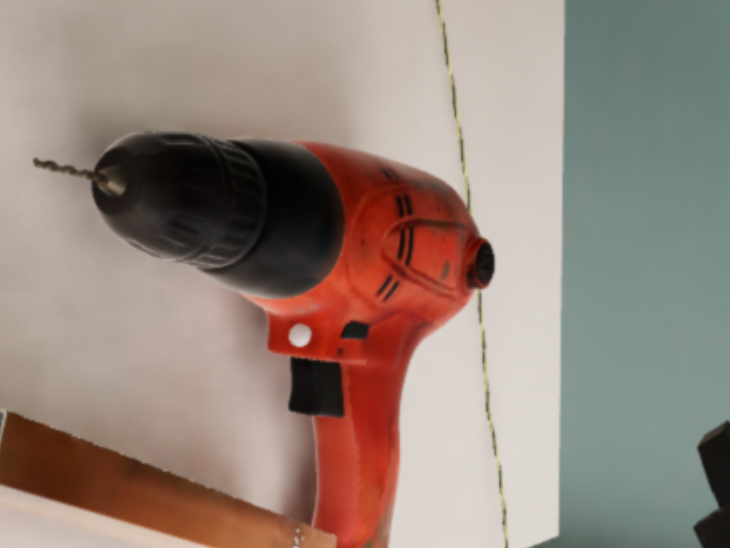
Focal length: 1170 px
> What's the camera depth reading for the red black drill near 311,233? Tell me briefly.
The red black drill near 311,233 has a depth from the camera of 401 mm.
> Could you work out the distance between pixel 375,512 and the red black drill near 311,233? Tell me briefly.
The real-world distance between pixel 375,512 and the red black drill near 311,233 is approximately 149 mm.
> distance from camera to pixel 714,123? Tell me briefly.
Pixel 714,123 lies at roughly 1502 mm from the camera.
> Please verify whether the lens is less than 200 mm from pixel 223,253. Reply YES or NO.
NO.
